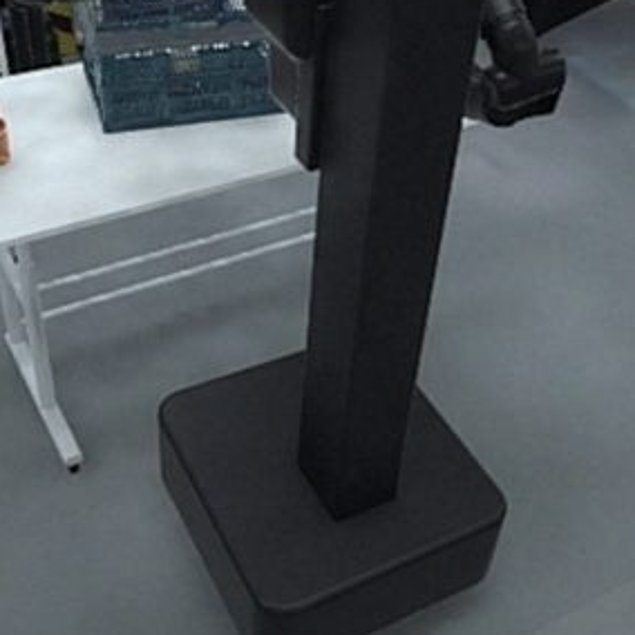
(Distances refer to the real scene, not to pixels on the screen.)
how far is it pixel [139, 504] to pixel [607, 309]
About 149 centimetres.
i need the depth for the dark teal basket located at [218, 99]
About 226 centimetres.
how far between pixel [497, 99] and the dark teal basket located at [218, 99]
About 85 centimetres.
Straight-line distance, pixel [218, 448] to pixel [573, 421]?
About 103 centimetres.
How far into the scene is pixel [607, 309], counting from the camera?
About 301 centimetres.
